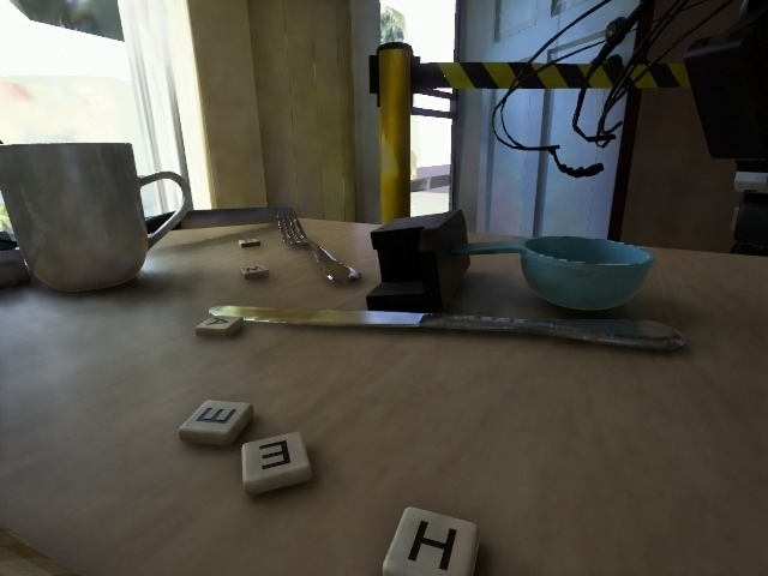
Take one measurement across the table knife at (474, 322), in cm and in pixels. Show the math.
Actual span: about 24.8 cm
Edge pixels: (218, 305), (683, 336)
Span in the image = sqrt((683 - 218)^2 + (336 - 305)^2) = 466 px
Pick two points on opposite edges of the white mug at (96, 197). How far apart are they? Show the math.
Actual span: about 10.0 cm
Edge pixels: (96, 143), (96, 289)
Span in the image = 289 - 143 = 146 px
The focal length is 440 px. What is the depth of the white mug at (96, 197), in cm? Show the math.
Distance = focal length * actual span / span in the image = 440 * 10.0 / 146 = 30.1 cm
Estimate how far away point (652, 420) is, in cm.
15.0
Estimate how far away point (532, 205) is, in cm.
149.9
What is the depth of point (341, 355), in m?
0.203
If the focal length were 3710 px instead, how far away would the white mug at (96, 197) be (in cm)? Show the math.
Distance = focal length * actual span / span in the image = 3710 * 10.0 / 146 = 254.1 cm
